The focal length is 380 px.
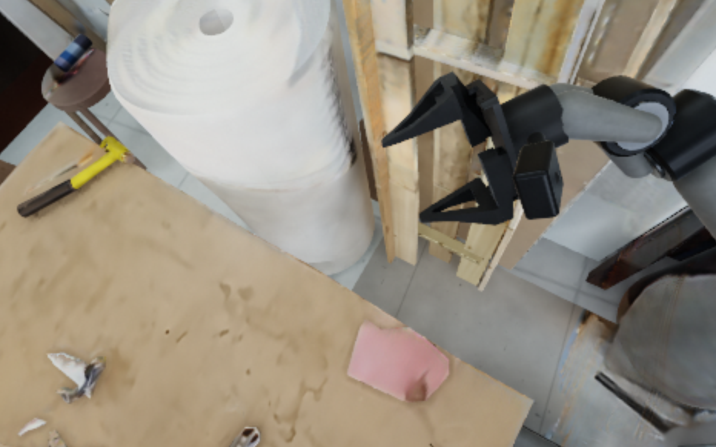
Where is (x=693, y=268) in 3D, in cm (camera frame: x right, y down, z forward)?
(95.9, 13.3, 109.8)

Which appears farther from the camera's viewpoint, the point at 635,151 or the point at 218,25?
the point at 218,25

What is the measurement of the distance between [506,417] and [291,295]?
40.1 centimetres

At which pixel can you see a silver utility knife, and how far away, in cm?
(252,435), 58.8 cm

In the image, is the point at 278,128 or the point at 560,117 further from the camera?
the point at 278,128

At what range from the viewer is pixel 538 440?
42.99 inches

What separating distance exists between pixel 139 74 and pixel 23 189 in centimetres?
43.4

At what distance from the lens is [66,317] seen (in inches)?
27.97

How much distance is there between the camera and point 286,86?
0.638m

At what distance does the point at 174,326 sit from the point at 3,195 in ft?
1.789

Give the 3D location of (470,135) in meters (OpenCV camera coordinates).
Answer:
(0.106, -0.082, 0.368)

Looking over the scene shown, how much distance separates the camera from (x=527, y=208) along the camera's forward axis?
27.5 centimetres

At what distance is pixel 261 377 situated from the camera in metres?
0.631

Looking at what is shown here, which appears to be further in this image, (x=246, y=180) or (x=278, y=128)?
(x=246, y=180)

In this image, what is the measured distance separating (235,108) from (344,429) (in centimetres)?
54.7

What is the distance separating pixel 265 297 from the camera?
0.685m

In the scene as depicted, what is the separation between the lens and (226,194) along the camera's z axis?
89.7cm

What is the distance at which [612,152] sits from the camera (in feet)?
1.102
